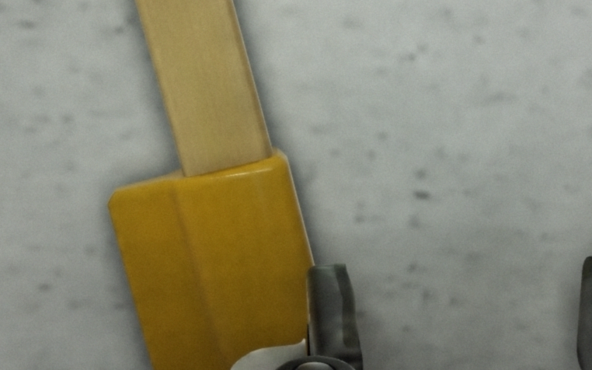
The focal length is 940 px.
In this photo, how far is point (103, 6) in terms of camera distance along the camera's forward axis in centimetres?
17.5

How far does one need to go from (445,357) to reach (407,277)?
0.021 metres

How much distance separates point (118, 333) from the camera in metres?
0.196

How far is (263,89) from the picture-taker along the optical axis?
0.182 m

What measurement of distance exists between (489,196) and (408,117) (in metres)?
0.024

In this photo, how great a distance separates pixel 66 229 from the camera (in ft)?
0.618

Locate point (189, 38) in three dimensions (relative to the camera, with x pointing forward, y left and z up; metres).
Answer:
(0.170, 0.019, 0.027)

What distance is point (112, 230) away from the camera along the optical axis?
18.9 cm

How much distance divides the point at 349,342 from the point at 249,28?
70 mm

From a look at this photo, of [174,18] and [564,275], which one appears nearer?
[174,18]

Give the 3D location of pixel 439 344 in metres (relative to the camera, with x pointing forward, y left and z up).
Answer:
(0.200, -0.030, -0.034)

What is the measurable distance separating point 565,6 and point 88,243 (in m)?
0.104

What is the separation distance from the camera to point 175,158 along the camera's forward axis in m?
0.185

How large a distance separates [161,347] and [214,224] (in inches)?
1.20

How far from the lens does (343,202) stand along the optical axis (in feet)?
0.622

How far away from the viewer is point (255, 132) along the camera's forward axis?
0.177m

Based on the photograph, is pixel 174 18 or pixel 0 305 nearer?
pixel 174 18

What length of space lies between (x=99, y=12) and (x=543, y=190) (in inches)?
3.71

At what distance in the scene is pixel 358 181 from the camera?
188mm

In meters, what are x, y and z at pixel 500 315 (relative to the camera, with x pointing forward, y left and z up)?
(0.199, -0.043, -0.028)
